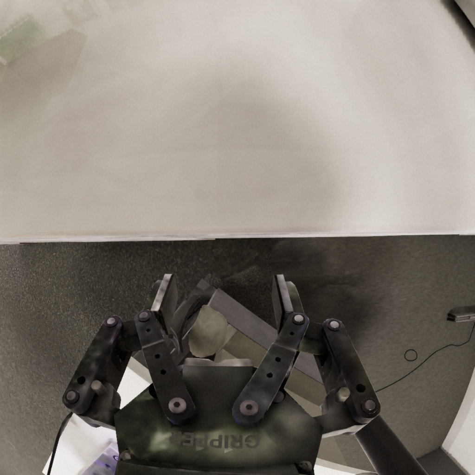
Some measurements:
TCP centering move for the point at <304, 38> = right 1.8 in, then up 6.1 in
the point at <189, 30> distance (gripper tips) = 6.4 in
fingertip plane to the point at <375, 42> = 0.4 in
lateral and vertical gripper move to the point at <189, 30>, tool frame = left 0.7 in, then up 6.4 in
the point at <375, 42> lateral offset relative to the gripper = right 3.7 in
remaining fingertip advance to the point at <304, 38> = 0.2 in
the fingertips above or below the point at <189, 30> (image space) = below
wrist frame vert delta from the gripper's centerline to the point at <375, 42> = up 6.5 in
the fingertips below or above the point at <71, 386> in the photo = above
